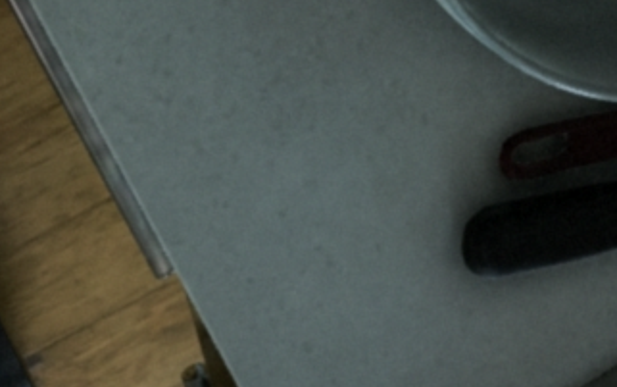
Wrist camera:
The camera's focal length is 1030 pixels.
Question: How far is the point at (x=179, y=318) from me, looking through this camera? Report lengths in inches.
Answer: 53.5 inches.

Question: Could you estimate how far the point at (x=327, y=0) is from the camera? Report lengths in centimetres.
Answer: 37.5 centimetres.

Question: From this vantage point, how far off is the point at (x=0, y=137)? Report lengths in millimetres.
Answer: 1246 millimetres.

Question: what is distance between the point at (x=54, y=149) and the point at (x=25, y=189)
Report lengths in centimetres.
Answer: 6.3 centimetres.

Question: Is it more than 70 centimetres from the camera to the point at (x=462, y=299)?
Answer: No.

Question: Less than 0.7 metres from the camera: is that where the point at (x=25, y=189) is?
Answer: No.

